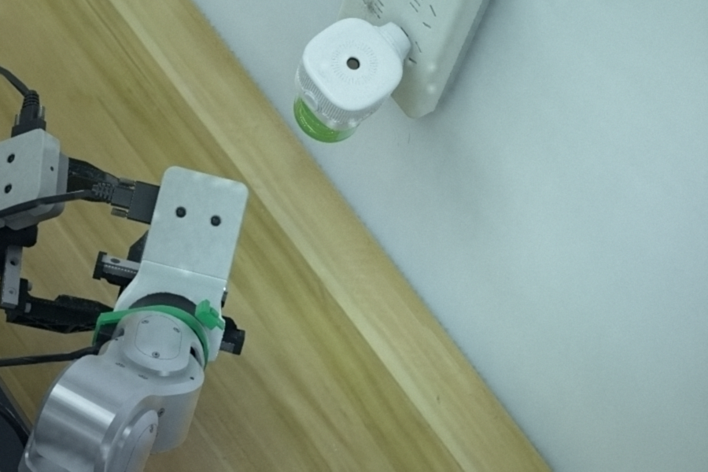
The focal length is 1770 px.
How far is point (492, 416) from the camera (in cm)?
127.4
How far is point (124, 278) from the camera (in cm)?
102.5
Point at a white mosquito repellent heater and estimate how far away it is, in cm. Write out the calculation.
Position in the image: (345, 97)
Opposite edges: (310, 109), (395, 24)
Apparent size = √((395 − 310)² + (109 − 24)²) = 120 px
Physical size ≈ 7.5 cm
Depth = focal length × physical size ÷ apparent size = 1770 × 7.5 ÷ 120 = 110.6 cm
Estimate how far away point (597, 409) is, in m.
1.193
